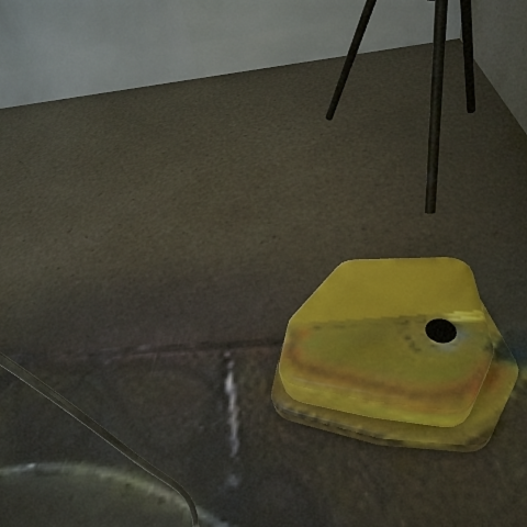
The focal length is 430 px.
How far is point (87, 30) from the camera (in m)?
1.297
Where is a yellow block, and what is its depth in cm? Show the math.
Pixel: (357, 345)
Edges: (284, 340), (514, 359)
Size in the image = √((514 − 284)² + (359 − 340)²) = 231 px
Physical size ≈ 27.3 cm
Depth = focal length × physical size ÷ size in the image = 430 × 27.3 ÷ 231 = 50.8 cm
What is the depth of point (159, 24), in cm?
127.1
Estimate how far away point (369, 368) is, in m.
0.471
